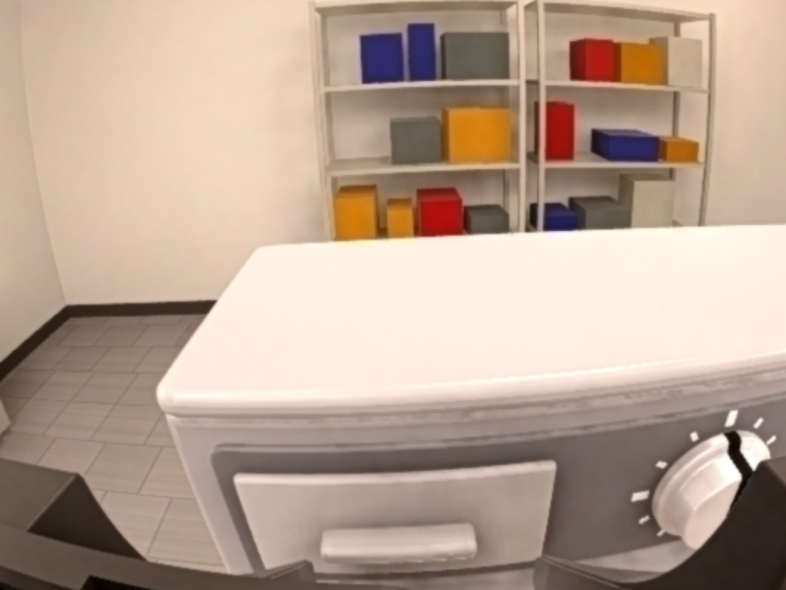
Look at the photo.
Relative to the jaws, the side-to-side position of the washing machine soap drawer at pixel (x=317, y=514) is 33 mm left.
Relative to the jaws, the side-to-side position of the spot at pixel (x=309, y=258) is 52 mm left.
Relative to the jaws, the side-to-side position of the spot at pixel (x=686, y=231) is 145 mm right.
Relative to the jaws, the side-to-side position of the spot at pixel (x=301, y=520) is 38 mm left.
